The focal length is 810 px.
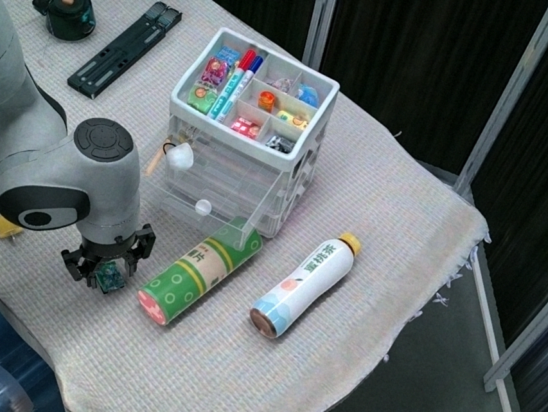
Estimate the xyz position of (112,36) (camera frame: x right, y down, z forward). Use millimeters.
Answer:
(-312, -328, 1574)

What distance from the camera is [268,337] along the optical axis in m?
1.242

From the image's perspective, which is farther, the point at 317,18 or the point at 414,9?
the point at 317,18

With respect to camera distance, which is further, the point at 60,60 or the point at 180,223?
the point at 60,60

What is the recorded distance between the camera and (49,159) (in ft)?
3.169

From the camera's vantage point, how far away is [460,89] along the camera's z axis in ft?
6.727

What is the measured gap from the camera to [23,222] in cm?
98.9

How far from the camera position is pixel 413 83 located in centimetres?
211.2

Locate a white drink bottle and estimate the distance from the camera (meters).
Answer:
[305, 280], 1.256 meters

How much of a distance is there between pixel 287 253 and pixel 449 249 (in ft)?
0.929

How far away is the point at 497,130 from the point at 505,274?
0.359 meters

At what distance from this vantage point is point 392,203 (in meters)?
1.440

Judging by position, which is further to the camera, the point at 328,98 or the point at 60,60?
the point at 60,60

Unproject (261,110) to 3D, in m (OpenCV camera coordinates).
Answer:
(-0.019, -0.143, 1.221)

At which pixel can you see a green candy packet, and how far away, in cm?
(199, 92), 124.6 cm

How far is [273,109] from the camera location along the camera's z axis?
1.271m

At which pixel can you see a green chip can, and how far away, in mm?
(193, 275), 1226 mm

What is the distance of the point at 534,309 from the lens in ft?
6.025

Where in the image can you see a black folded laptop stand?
[141, 30]

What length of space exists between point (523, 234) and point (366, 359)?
79.3 centimetres

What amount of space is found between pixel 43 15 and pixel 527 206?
1138 millimetres

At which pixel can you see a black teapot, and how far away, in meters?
(71, 28), 1.523 meters

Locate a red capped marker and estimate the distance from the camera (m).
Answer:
(225, 96), 1.239 m
